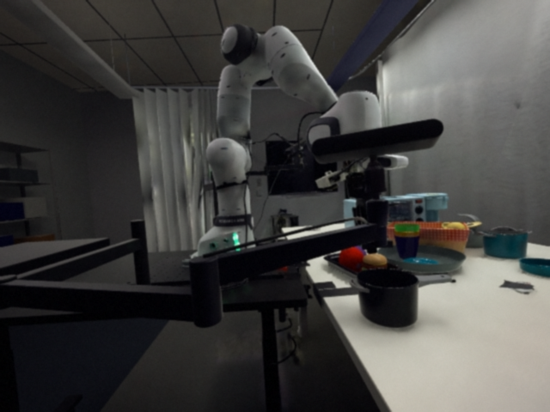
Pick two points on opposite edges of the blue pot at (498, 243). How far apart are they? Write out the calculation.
Physical size ~ 7.8 cm
Edges: (505, 235), (506, 259)
Apparent size = sqrt((506 - 505)**2 + (259 - 235)**2) = 24 px
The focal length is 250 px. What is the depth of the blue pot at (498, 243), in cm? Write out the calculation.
Distance = focal length * physical size / apparent size = 250 * 7.8 / 24 = 81.2 cm
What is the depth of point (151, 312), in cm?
21.3
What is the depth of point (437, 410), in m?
0.288
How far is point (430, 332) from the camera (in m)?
0.438
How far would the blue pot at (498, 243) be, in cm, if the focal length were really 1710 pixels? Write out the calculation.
Distance = focal length * physical size / apparent size = 1710 * 7.8 / 24 = 555.8 cm
